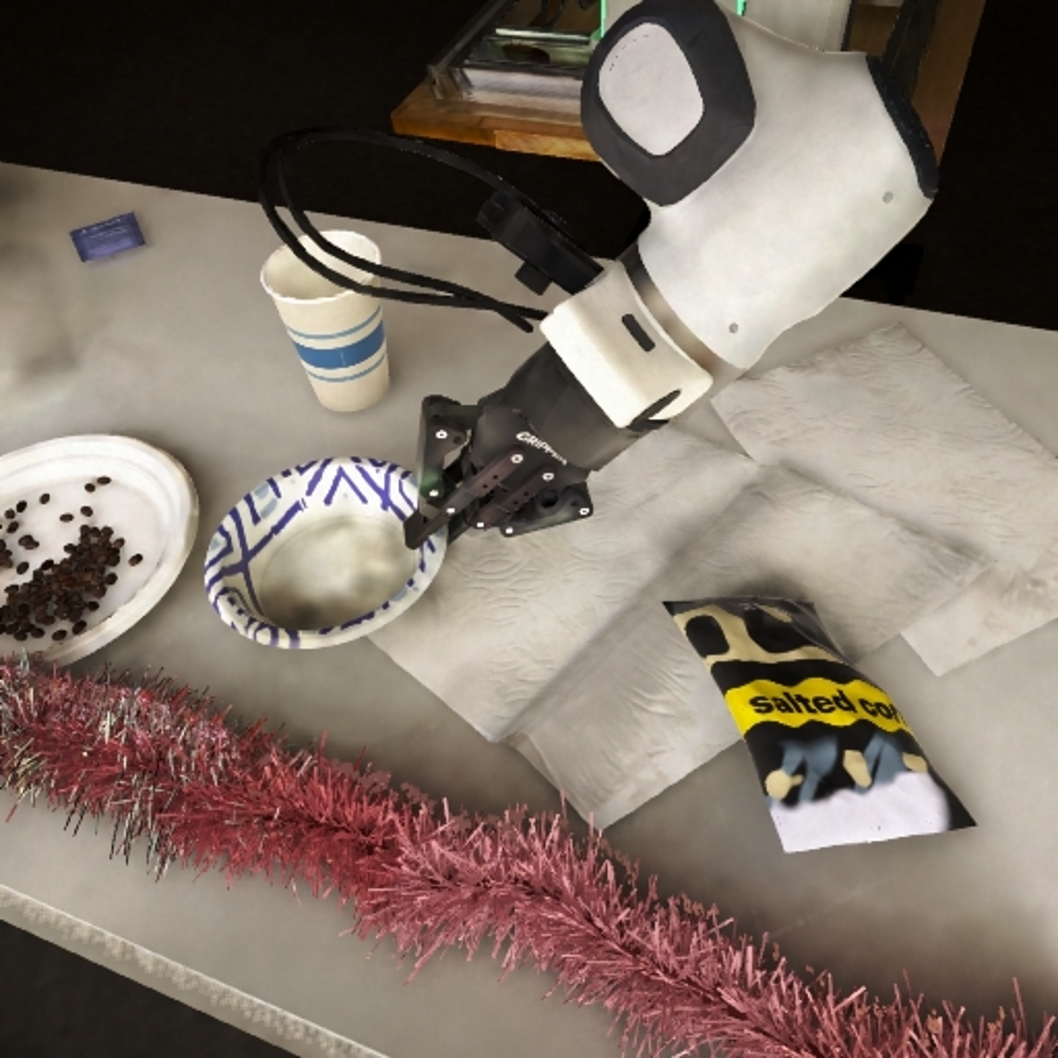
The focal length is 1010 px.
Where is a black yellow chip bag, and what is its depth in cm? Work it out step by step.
Pixel: (796, 680)
Opposite edges: (762, 597), (882, 840)
Apparent size = √((882 − 762)² + (840 − 597)²) = 271 px
Real size ≈ 15.1 cm
Depth = focal length × real size ÷ apparent size = 1010 × 15.1 ÷ 271 = 56.3 cm
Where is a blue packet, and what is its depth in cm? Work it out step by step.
Pixel: (112, 236)
Opposite edges: (75, 247), (140, 227)
Apparent size = √((140 − 75)² + (247 − 227)²) = 68 px
Real size ≈ 6.4 cm
Depth = focal length × real size ÷ apparent size = 1010 × 6.4 ÷ 68 = 95.1 cm
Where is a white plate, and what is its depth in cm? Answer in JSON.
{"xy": [133, 503], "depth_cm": 74.4}
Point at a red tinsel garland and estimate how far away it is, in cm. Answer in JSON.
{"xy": [156, 747], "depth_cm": 56.8}
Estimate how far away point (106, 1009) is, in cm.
131.8
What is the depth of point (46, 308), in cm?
92.8
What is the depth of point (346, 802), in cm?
51.7
